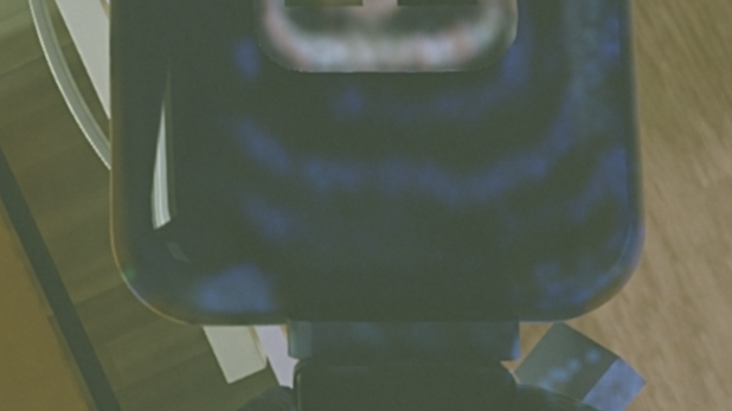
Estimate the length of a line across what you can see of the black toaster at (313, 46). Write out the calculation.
Actual size: about 8.7 cm
Opposite edges: (109, 48), (635, 44)
Size in the image = sqrt((635 - 109)^2 + (48 - 44)^2) = 526 px
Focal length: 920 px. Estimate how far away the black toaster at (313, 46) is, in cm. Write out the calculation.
Depth = focal length * actual size / size in the image = 920 * 8.7 / 526 = 15.2 cm
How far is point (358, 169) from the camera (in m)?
0.15
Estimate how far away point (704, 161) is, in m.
0.32
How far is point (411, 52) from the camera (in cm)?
14.9
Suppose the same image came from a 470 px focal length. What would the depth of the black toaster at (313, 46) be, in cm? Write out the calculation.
Depth = focal length * actual size / size in the image = 470 * 8.7 / 526 = 7.8 cm
